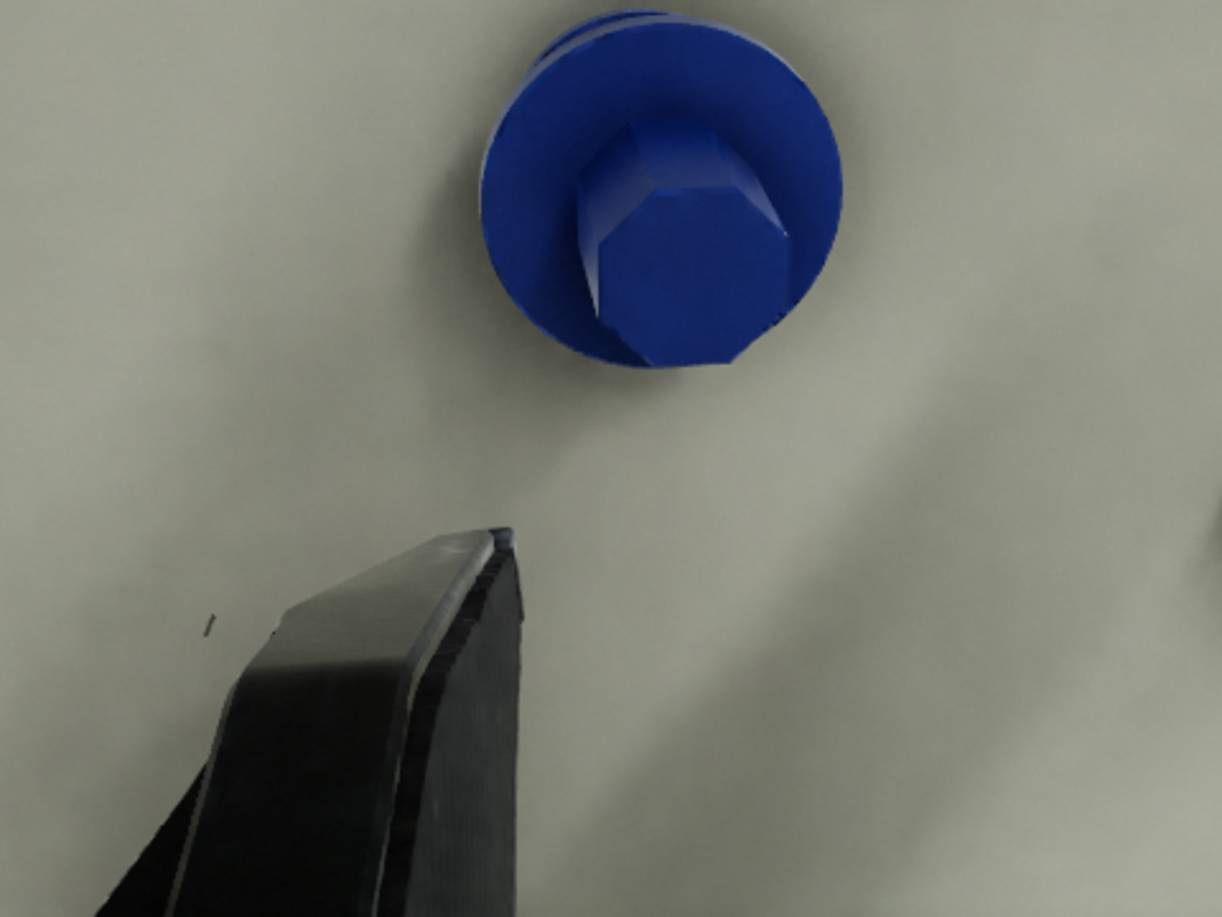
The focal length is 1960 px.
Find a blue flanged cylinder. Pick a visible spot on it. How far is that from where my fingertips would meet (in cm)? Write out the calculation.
Where the fingertips would meet: at (875, 532), depth ~ 10.6 cm
Blue flanged cylinder: at (645, 141), depth ~ 11.7 cm
Forward = object depth - fingertip depth = 11.7 - 10.6 = 1.1 cm
Right of the fingertips ~ -1.3 cm
Down from the fingertips ~ -2.3 cm
Straight-line distance = sqrt(forward**2 + right**2 + down**2) = sqrt(1.1**2 + (-1.3)**2 + (-2.3)**2) = 2.9 cm
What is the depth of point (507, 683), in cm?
9.8
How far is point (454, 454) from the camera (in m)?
0.15
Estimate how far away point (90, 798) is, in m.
0.16
